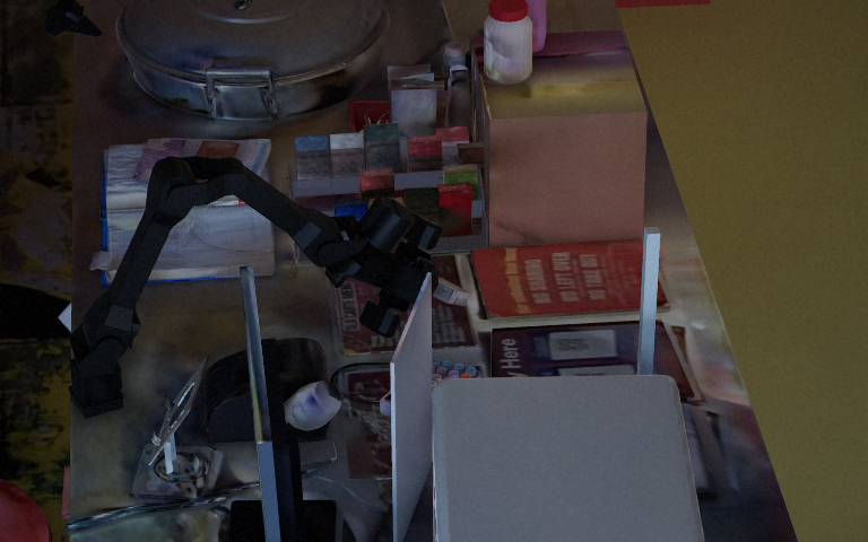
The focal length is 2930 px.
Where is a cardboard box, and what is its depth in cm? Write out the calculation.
Location: (575, 177)
Endpoints: (482, 142), (646, 134)
Span in the image = sqrt((646 - 482)^2 + (142 - 134)^2) = 164 px
Actual span ≈ 26.0 cm
Distance = focal length * actual span / span in the image = 2930 * 26.0 / 164 = 464.5 cm
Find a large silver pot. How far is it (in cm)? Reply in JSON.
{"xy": [167, 86], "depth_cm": 512.9}
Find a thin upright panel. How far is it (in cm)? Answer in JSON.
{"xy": [269, 424], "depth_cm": 372.8}
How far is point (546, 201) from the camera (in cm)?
470.1
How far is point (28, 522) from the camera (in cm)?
457.5
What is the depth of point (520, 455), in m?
3.548
